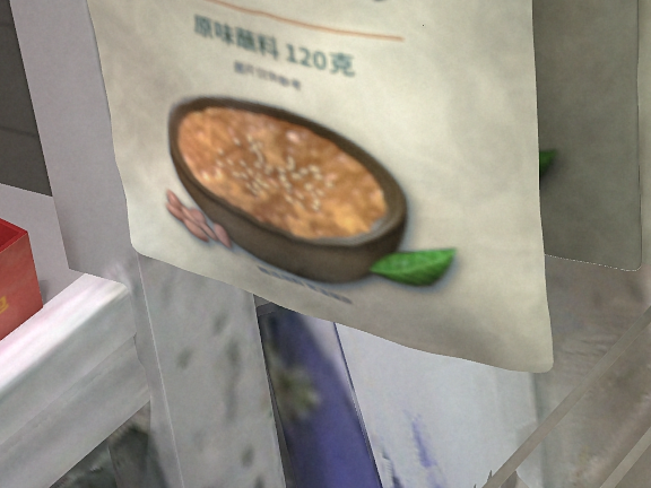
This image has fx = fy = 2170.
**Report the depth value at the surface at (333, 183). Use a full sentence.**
The surface at (333, 183) is at a depth of 56.3 centimeters.

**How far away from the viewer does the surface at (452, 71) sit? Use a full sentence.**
The camera sees the surface at (452, 71) at a depth of 53.3 centimeters.

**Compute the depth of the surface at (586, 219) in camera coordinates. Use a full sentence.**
As far as I can tell, the surface at (586, 219) is 61.4 centimeters from the camera.

